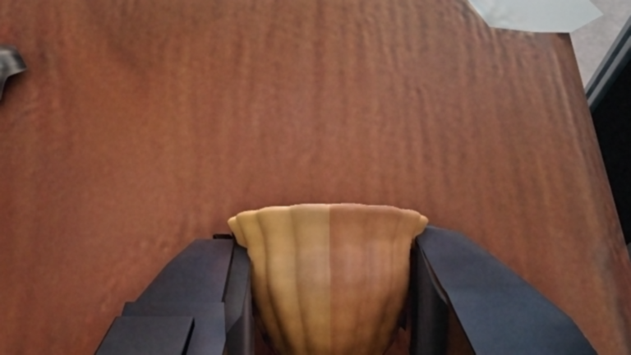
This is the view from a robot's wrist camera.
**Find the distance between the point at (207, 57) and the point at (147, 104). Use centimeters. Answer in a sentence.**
distance from the point at (207, 57) to the point at (147, 104) is roughly 2.1 cm

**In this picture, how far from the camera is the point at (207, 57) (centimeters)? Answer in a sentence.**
Measured from the camera, the point at (207, 57) is 16.2 cm away.

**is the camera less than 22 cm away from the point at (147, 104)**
Yep.

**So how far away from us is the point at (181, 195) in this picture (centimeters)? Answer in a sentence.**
The picture puts the point at (181, 195) at a depth of 14.5 cm.

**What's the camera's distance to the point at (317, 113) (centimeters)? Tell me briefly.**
The scene depth at the point at (317, 113) is 15.2 cm.

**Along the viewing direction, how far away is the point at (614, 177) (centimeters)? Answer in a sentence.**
From where the picture was taken, the point at (614, 177) is about 43.9 cm away.

